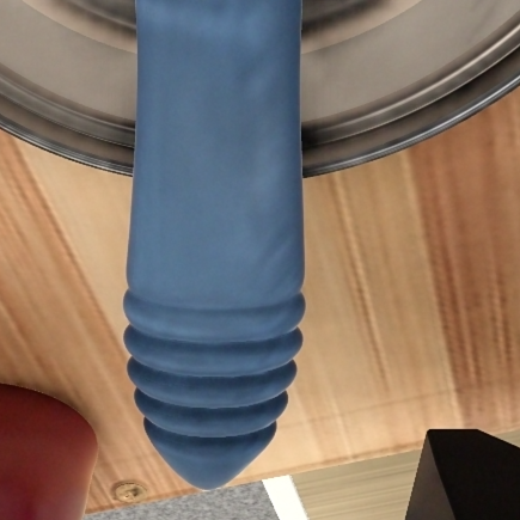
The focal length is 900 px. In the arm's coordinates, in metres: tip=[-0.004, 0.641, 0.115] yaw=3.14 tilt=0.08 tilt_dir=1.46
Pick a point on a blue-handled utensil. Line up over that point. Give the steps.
Blue-handled utensil: pixel (212, 156)
Spot straight below the gripper: (176, 386)
Offset right in the image: about 0.004 m
Offset up in the image: about 0.029 m
Image right, in the arm's axes = (cos(yaw), sin(yaw)) = (cos(3.14), sin(3.14)) = (-1.000, 0.002)
Image up, in the arm's axes = (-sin(yaw), cos(yaw)) = (-0.002, -1.000)
Move = offset right * image right + offset up * image up = 0.004 * (-1.000, 0.002) + 0.029 * (-0.002, -1.000) = (-0.004, -0.029) m
Target = tip + move = (-0.004, 0.641) + (-0.004, -0.029) = (-0.008, 0.612) m
Distance to move = sqrt((-0.004)^2 + (-0.029)^2) = 0.029 m
Lined up already (within 0.02 m)? 0.029 >= 0.02, so no
